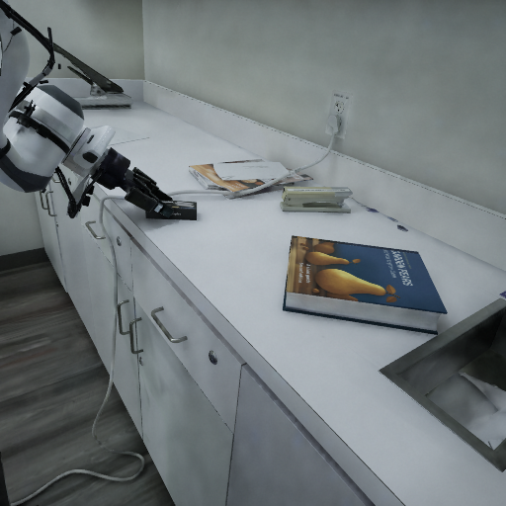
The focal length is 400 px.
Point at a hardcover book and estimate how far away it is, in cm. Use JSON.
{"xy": [404, 282], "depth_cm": 64.7}
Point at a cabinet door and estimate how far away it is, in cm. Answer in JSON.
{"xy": [180, 423], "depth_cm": 88.7}
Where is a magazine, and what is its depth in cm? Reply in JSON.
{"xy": [210, 175], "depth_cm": 108.1}
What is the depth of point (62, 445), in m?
1.311
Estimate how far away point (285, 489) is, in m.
0.559
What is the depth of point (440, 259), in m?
0.828
